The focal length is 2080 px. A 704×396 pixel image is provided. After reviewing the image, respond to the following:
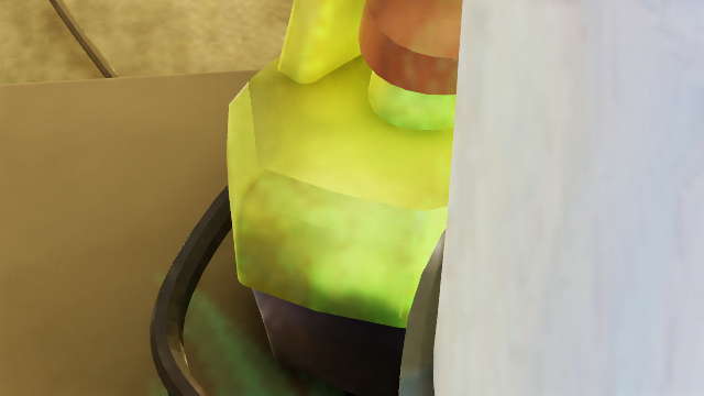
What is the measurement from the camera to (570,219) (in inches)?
6.74

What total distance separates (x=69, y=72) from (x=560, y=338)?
4.937ft

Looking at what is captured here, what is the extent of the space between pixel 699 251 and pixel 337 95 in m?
0.30

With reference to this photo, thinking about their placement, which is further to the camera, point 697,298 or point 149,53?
point 149,53

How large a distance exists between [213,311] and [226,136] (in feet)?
0.20

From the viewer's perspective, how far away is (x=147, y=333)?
0.49 metres

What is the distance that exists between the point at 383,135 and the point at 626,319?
277 millimetres

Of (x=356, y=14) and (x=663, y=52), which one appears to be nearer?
(x=663, y=52)

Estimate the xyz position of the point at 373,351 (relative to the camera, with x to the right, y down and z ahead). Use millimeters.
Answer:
(5, 34, 457)

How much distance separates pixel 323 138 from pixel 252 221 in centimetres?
2.4

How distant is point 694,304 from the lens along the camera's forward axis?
0.16 metres

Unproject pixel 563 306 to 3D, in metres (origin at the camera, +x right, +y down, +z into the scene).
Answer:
(0.018, 0.009, 0.178)

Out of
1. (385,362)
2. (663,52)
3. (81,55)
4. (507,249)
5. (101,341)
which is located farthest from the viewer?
(81,55)

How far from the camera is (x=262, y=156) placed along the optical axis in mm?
444

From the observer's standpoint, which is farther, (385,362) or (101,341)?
(101,341)

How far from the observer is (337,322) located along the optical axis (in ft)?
1.49

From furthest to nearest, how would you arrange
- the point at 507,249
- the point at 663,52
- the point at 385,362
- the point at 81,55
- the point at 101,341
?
the point at 81,55, the point at 101,341, the point at 385,362, the point at 507,249, the point at 663,52

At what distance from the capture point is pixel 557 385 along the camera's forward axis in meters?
0.18

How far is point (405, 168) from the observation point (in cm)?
43.5

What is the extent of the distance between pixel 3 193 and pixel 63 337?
0.05 metres

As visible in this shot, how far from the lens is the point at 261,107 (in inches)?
17.93

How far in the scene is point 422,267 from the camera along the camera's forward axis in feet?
1.42

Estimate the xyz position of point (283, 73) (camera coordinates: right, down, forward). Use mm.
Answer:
(-15, -28, 462)
